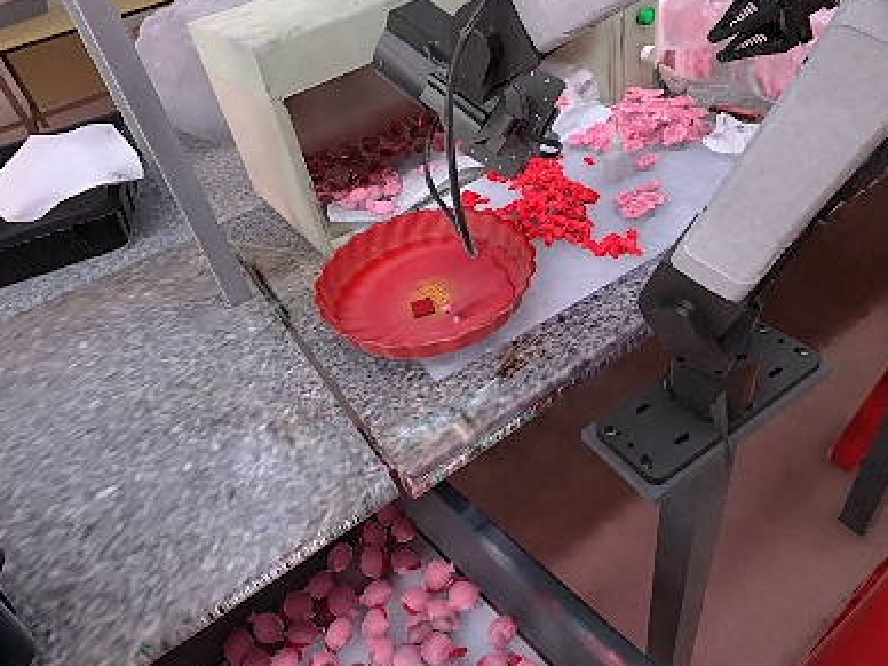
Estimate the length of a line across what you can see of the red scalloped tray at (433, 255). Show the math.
Physical size: about 24.8 cm
Edges: (314, 283), (530, 283)
Size in pixels = 530 - 314 = 216 px
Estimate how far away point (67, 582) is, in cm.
48.5
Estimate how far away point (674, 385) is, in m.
0.484
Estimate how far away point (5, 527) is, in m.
0.543
